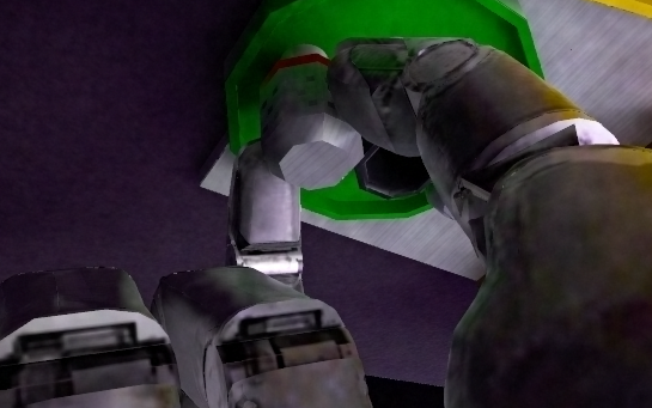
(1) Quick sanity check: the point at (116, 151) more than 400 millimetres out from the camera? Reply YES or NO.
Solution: NO
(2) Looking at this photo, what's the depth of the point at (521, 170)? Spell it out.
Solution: Seventy-eight millimetres
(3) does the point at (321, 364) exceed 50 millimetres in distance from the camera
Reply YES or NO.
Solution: YES
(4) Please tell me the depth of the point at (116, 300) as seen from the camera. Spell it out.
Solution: Sixty-six millimetres
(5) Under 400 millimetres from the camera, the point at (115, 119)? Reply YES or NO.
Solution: YES
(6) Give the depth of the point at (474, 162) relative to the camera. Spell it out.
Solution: Eighty-six millimetres
